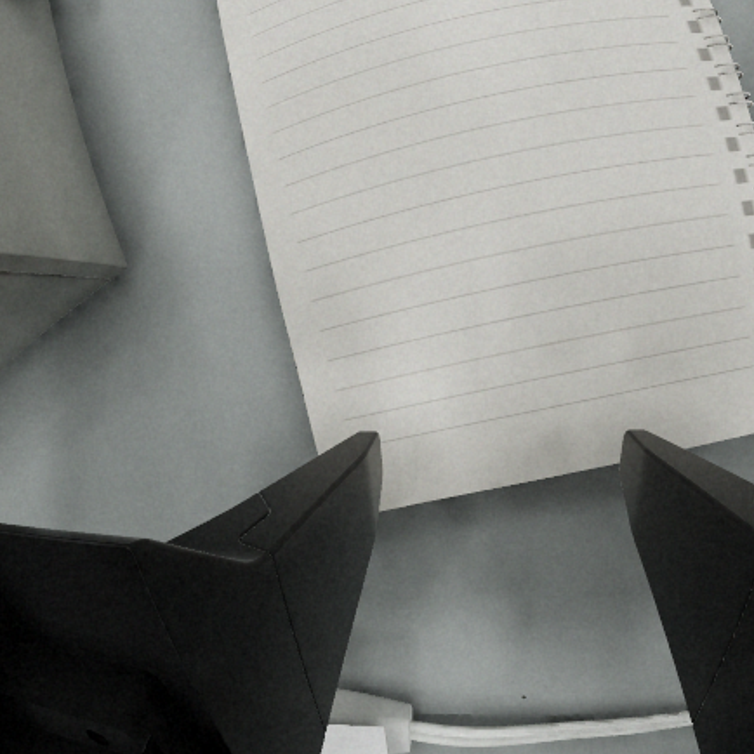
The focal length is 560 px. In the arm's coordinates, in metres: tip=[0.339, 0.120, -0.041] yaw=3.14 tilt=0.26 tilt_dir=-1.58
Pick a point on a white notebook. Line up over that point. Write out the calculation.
White notebook: at (513, 259)
Spot straight below the gripper: (496, 429)
Error right in the picture ≈ 0.005 m
Error up in the picture ≈ 0.041 m
Picture right, in the arm's axes = (cos(yaw), sin(yaw)) = (cos(3.14), sin(3.14)) = (-1.000, 0.002)
Picture up, in the arm's axes = (-sin(yaw), cos(yaw)) = (-0.002, -1.000)
Move = error right * picture right + error up * picture up = 0.005 * (-1.000, 0.002) + 0.041 * (-0.002, -1.000) = (-0.005, -0.041) m
New position = tip + move = (0.339, 0.120) + (-0.005, -0.041) = (0.334, 0.079) m
Distance to move = sqrt((-0.005)^2 + (-0.041)^2) = 0.041 m
Lined up already (within 0.02 m)? 0.041 >= 0.02, so no
